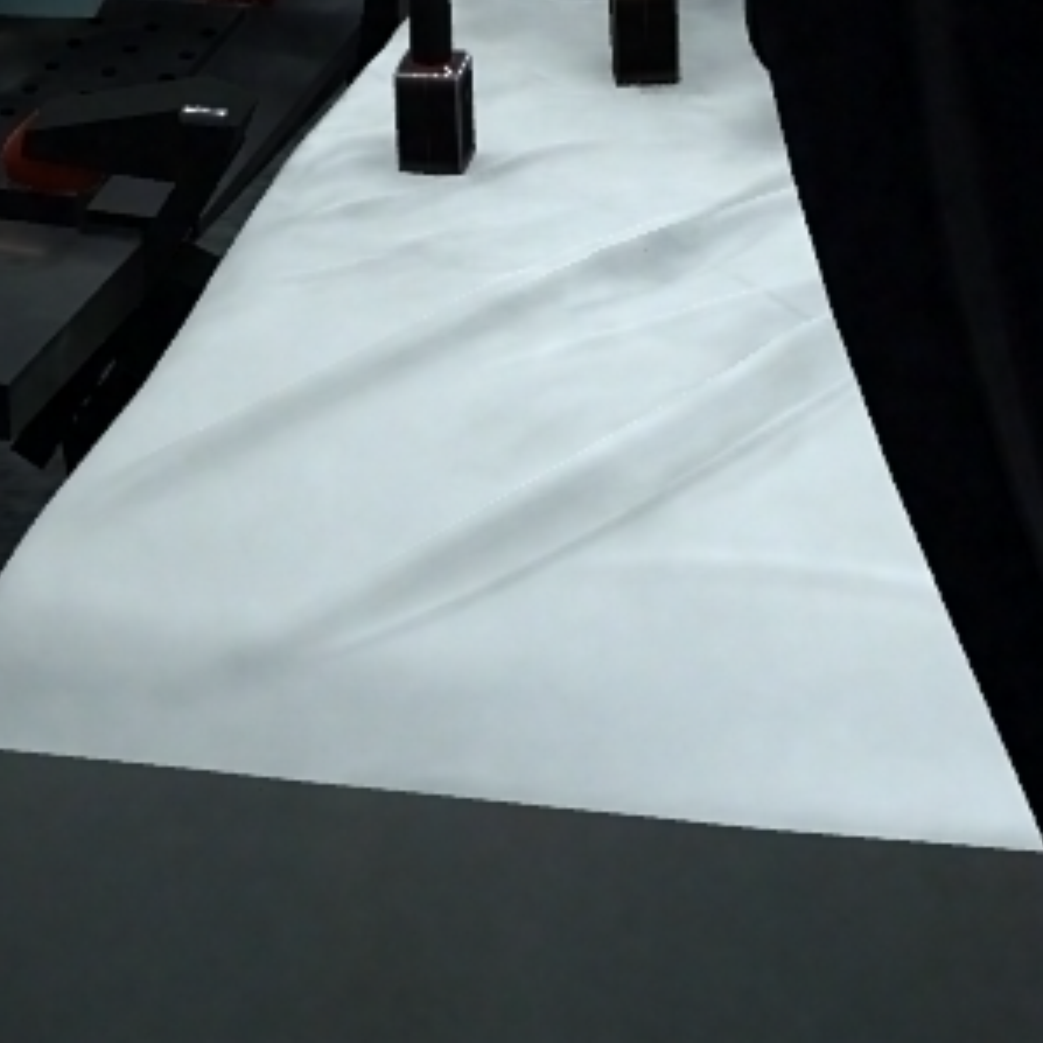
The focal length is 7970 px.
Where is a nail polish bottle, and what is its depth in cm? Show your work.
Pixel: (435, 103)
Edges: (432, 66), (437, 174)
Apparent size = √((437 − 432)² + (174 − 66)²) = 108 px
Physical size ≈ 4.5 cm
Distance from the camera = focal length × physical size ÷ apparent size = 7970 × 4.5 ÷ 108 = 332.1 cm
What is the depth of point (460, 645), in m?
2.773
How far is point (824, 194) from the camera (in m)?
2.250
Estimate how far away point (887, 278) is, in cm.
227.0
